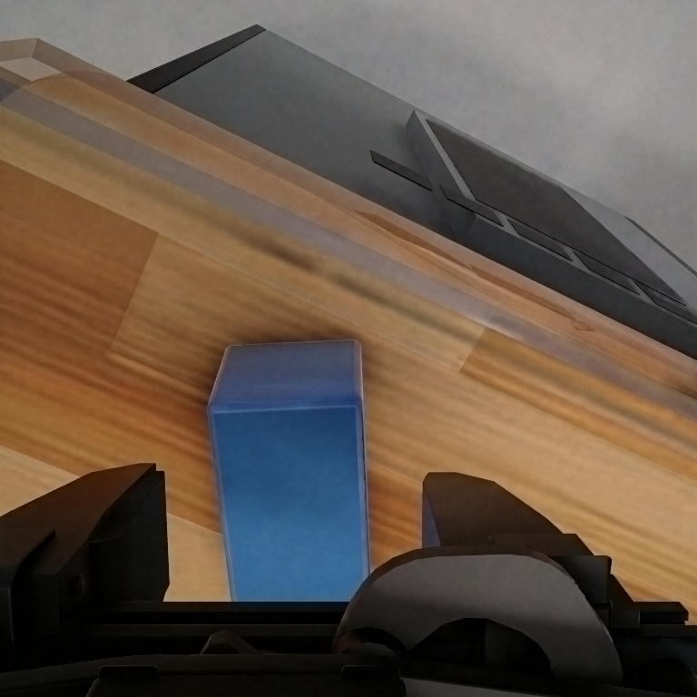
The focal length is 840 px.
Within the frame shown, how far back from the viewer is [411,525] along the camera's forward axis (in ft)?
0.64

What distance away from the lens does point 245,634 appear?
0.10m

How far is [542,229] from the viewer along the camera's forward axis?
316mm

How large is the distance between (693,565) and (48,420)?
0.15 meters

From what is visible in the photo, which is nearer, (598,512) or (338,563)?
(338,563)

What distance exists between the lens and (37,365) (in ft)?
0.59

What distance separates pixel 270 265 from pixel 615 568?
110 millimetres

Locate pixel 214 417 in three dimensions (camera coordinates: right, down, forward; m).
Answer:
(-0.024, 0.012, 0.151)

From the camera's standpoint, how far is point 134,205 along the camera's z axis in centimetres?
16.6

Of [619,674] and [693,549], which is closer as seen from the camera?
[619,674]

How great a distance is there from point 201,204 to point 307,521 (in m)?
0.07

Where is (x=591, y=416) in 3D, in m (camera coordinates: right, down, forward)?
(0.054, 0.015, 0.185)

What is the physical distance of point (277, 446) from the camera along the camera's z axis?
0.15 meters

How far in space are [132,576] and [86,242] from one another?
79 millimetres

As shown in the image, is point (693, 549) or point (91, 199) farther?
point (693, 549)

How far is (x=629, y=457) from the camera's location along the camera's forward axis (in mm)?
189

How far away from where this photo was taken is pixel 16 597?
0.302ft
